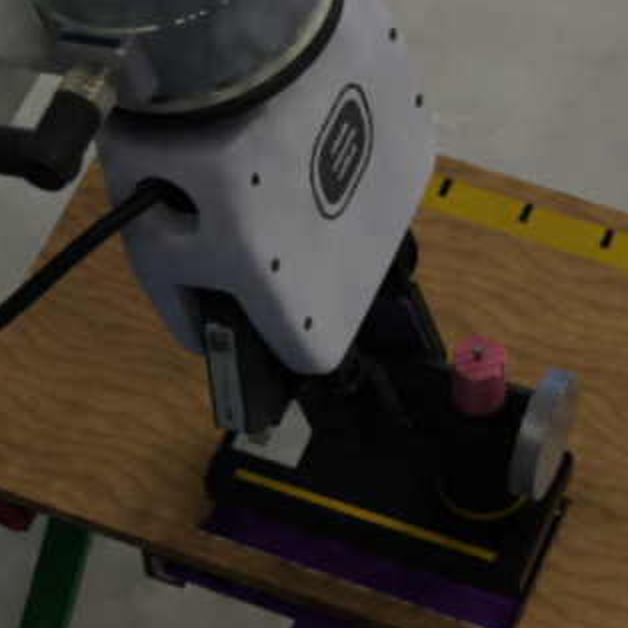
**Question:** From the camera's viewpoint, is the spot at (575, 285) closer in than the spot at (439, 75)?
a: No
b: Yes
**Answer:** b

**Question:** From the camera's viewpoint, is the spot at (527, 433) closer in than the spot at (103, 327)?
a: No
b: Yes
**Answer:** b

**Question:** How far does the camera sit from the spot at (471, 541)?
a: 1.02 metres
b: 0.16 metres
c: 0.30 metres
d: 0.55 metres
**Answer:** a

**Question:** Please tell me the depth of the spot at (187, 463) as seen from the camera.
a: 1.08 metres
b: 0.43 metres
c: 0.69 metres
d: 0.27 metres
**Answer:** a

